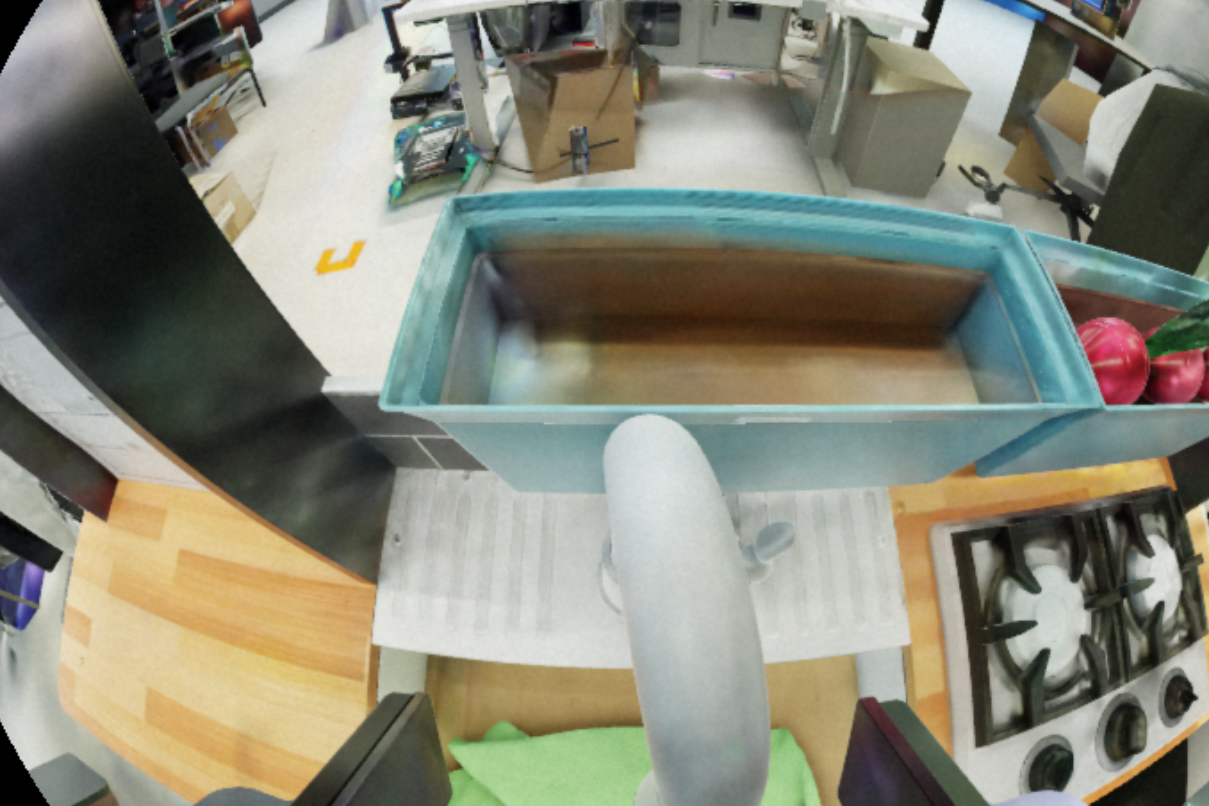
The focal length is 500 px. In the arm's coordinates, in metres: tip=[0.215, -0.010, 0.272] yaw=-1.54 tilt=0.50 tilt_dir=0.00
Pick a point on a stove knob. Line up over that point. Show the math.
Stove knob: pixel (1118, 723)
Going straight down, the gripper lands at: (645, 681)
Offset right in the picture ≈ 0.318 m
Offset up in the picture ≈ -0.083 m
Picture right, in the arm's axes = (cos(yaw), sin(yaw)) = (cos(-1.54), sin(-1.54)) = (0.031, -1.000)
Picture up, in the arm's axes = (-sin(yaw), cos(yaw)) = (1.000, 0.031)
Move = offset right * picture right + offset up * picture up = 0.318 * (0.031, -1.000) + (-0.083) * (1.000, 0.031) = (-0.073, -0.321) m
New position = tip + move = (0.215, -0.010) + (-0.073, -0.321) = (0.142, -0.331) m
Distance to move = sqrt((-0.073)^2 + (-0.321)^2) = 0.329 m
Lined up before moving (within 0.02 m)? 0.329 >= 0.02, so no
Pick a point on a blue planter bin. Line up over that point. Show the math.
Blue planter bin: pixel (687, 289)
Going straight down, the gripper lands at: (645, 681)
Offset right in the picture ≈ 0.017 m
Offset up in the picture ≈ 0.165 m
Picture right, in the arm's axes = (cos(yaw), sin(yaw)) = (cos(-1.54), sin(-1.54)) = (0.031, -1.000)
Picture up, in the arm's axes = (-sin(yaw), cos(yaw)) = (1.000, 0.031)
Move = offset right * picture right + offset up * picture up = 0.017 * (0.031, -1.000) + 0.165 * (1.000, 0.031) = (0.166, -0.012) m
New position = tip + move = (0.215, -0.010) + (0.166, -0.012) = (0.381, -0.022) m
Distance to move = sqrt(0.166^2 + (-0.012)^2) = 0.166 m
Lined up before moving (within 0.02 m)? 0.166 >= 0.02, so no
